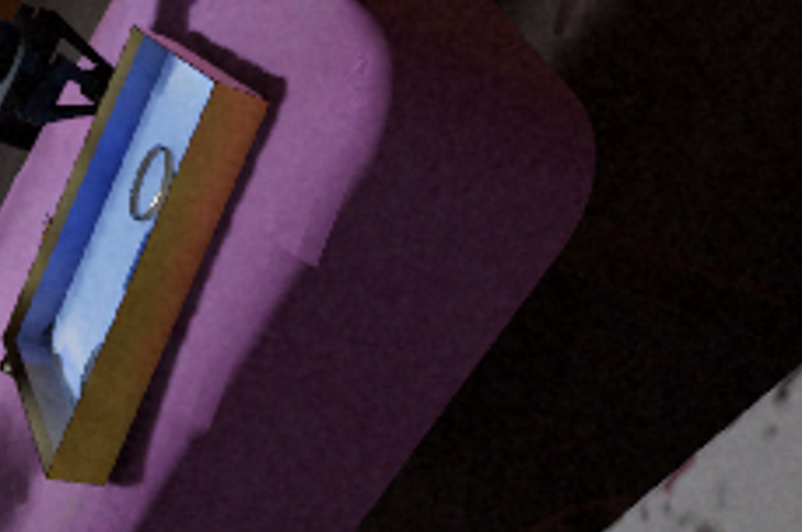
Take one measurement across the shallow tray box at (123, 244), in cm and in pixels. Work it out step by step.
Physical size ≈ 33.0 cm
Edges: (35, 450), (203, 59)
Apparent size = √((203 - 35)² + (450 - 59)²) = 426 px
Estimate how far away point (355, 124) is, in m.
0.626
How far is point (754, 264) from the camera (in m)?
1.023
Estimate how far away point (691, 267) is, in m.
0.905
